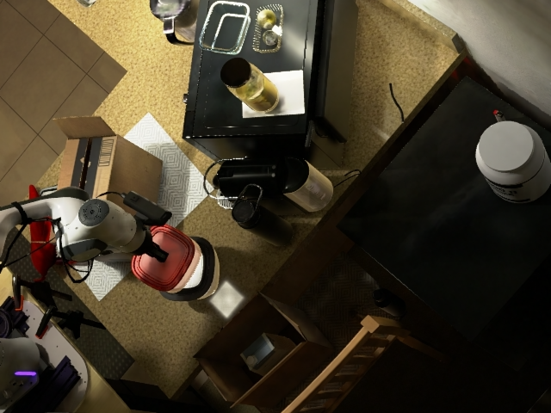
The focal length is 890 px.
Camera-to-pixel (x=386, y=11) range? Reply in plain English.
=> It's 250 cm away.
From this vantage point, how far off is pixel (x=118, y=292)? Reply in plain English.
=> 261 cm, roughly.
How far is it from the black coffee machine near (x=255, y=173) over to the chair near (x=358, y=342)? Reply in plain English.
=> I get 50 cm.
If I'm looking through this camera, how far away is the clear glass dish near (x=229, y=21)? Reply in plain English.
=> Looks like 233 cm.
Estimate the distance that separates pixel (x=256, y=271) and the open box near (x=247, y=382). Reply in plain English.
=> Around 35 cm, point to point.
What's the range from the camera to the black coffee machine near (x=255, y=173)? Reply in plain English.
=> It's roughly 227 cm from the lens.
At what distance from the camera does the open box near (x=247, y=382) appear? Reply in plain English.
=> Estimated at 256 cm.
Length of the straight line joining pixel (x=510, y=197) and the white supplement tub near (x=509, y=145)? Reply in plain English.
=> 19 cm or so.
